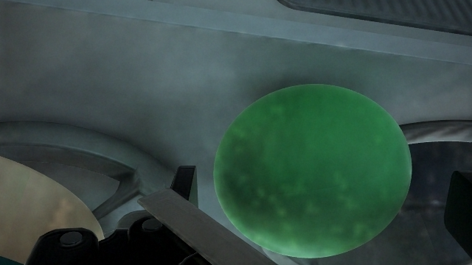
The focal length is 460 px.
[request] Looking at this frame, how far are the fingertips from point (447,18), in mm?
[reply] About 95 millimeters from point (447,18).
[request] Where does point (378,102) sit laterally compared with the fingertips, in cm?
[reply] That's 2.8 centimeters to the right.
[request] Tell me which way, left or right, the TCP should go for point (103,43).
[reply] It's left for point (103,43).
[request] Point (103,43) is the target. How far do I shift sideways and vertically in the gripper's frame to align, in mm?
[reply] In the gripper's own frame, pointing the fingers straight at point (103,43) calls for a shift of 78 millimeters to the left and 48 millimeters up.
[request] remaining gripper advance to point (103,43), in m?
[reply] Around 0.008 meters to go.
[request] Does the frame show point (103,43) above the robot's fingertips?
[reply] Yes.
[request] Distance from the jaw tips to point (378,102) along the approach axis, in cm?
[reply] About 2.4 centimeters along the axis.
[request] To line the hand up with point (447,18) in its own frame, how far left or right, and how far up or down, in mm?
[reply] You'd move 62 millimeters to the right and 53 millimeters up.
